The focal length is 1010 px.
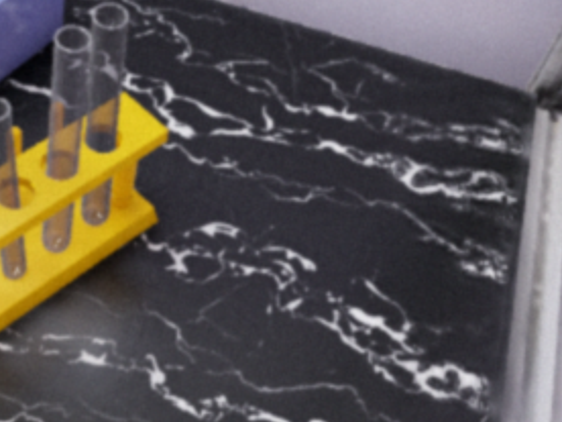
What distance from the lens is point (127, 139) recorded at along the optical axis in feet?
1.884

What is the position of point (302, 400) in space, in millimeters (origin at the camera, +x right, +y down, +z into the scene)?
(12, 111, 601)

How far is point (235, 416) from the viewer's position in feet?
1.920

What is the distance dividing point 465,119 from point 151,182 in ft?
0.806

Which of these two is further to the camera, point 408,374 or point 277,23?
point 277,23

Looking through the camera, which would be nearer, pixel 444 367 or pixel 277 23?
pixel 444 367

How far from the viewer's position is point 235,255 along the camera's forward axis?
2.144ft

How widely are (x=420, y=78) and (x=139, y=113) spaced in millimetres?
278

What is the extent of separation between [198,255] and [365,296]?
0.109 metres

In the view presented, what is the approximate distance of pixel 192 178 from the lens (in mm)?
685

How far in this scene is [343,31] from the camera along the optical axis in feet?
2.854

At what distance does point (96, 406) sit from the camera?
0.570 metres

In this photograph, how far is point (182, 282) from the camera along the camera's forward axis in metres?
0.633

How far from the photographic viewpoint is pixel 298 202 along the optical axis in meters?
0.691

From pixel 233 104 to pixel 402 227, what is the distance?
0.489 ft

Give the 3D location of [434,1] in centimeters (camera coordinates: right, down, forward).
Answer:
(12.1, -16.7, 82.7)

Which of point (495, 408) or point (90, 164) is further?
point (495, 408)
